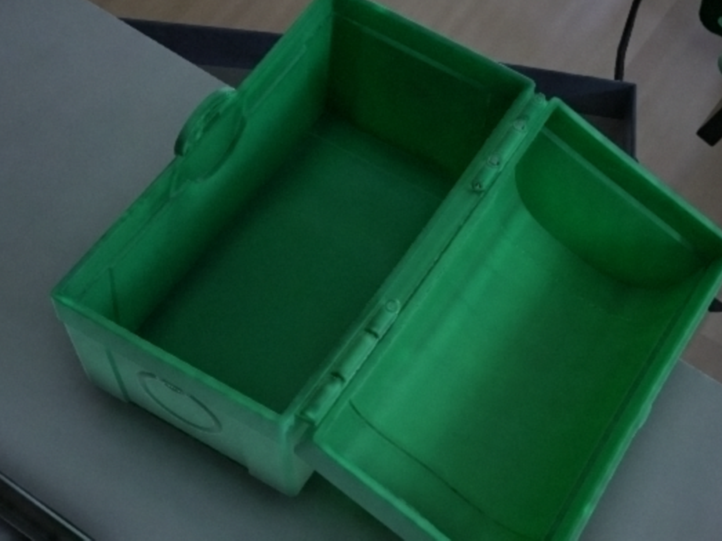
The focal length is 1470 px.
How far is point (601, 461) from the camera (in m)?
0.416
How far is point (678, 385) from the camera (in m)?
0.459
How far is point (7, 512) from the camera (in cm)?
41.6
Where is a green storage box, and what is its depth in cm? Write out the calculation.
Position in the image: (503, 311)
Opposite edges: (174, 151), (643, 422)
Apparent size = √((643 − 174)² + (422 − 151)²) = 542 px
Physical size ≈ 15.7 cm
Depth = focal length × physical size ÷ apparent size = 1470 × 15.7 ÷ 542 = 42.6 cm
